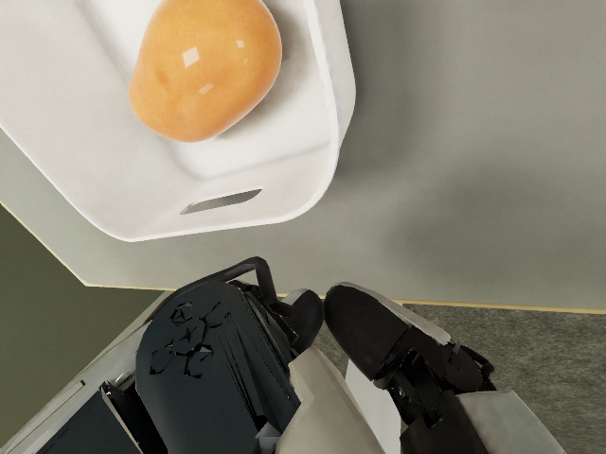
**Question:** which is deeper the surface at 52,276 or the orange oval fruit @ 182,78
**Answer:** The surface at 52,276.

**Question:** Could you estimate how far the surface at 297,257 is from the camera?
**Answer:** Around 0.25m.

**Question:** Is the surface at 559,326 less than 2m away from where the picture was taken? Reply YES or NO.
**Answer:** YES.

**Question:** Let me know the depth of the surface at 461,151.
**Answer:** Around 0.15m.

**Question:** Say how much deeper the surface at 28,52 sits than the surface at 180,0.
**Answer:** Around 0.04m.

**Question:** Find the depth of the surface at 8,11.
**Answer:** Around 0.15m.

